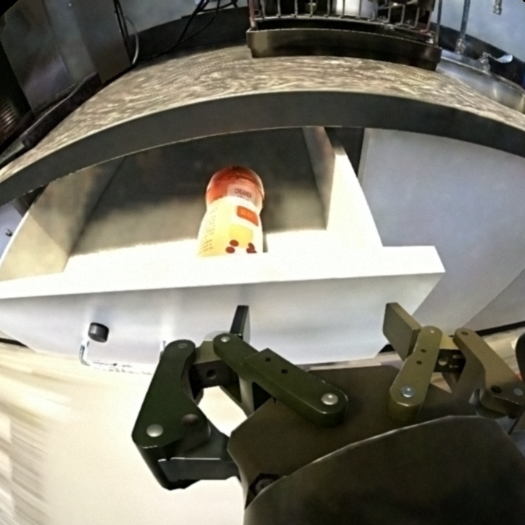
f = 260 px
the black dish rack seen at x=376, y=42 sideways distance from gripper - Right 118 mm.
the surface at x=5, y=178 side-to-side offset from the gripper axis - Left 384 mm.
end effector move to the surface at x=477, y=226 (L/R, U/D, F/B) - Right 298 mm; up 55 mm; forward 177 mm.
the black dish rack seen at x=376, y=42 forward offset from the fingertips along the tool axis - 176 mm.
